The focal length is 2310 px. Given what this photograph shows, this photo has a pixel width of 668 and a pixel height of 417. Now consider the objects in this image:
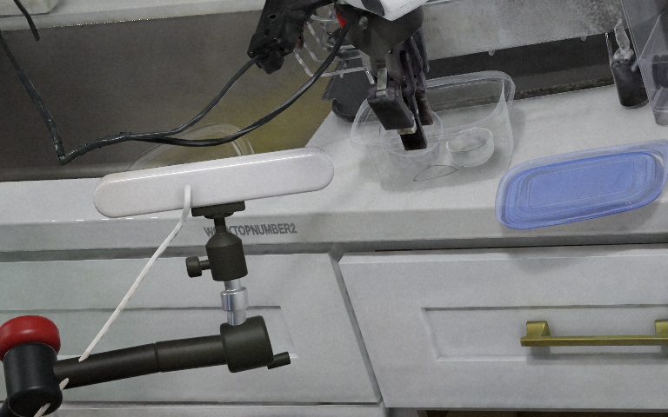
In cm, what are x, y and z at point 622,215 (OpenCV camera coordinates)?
(26.3, 0.7, 211.2)

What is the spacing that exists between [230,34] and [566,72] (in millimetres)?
589

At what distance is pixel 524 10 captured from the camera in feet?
7.425

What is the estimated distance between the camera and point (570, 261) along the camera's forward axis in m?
2.175

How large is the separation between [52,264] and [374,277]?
1.240ft

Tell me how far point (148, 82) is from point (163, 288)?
0.543 m

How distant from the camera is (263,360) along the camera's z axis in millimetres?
1690

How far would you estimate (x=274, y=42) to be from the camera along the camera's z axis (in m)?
2.036

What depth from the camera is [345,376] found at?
7.796ft

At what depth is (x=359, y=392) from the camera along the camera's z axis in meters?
2.381

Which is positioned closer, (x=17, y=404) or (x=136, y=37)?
(x=17, y=404)

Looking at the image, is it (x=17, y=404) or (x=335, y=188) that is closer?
(x=17, y=404)

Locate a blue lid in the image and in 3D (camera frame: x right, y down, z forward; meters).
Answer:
[612, 186], at (0.255, -0.020, 2.114)

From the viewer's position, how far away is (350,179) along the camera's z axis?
7.503 feet

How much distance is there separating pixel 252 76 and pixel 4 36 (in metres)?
0.347

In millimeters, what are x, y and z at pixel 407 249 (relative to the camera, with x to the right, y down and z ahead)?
(74, 42, 2342)

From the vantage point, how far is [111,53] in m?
2.888

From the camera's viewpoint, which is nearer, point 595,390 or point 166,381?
point 595,390
